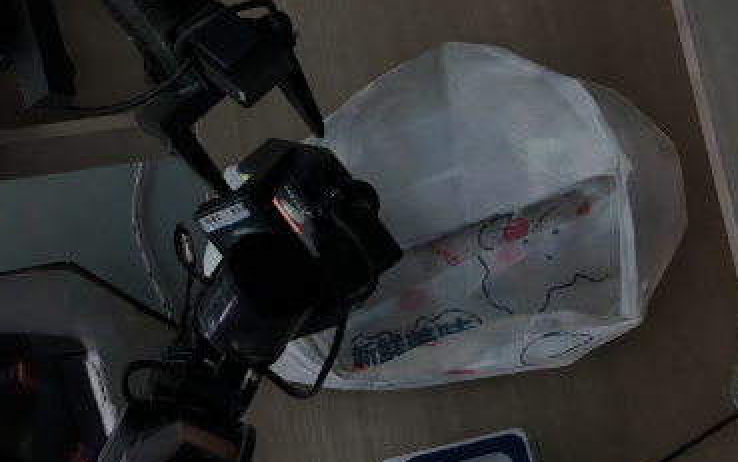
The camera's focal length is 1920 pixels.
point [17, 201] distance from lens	7 ft
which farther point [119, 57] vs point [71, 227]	point [71, 227]
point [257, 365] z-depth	4 ft
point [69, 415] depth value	7 ft
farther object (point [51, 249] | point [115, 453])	point [51, 249]
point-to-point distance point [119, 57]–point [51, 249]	2 ft
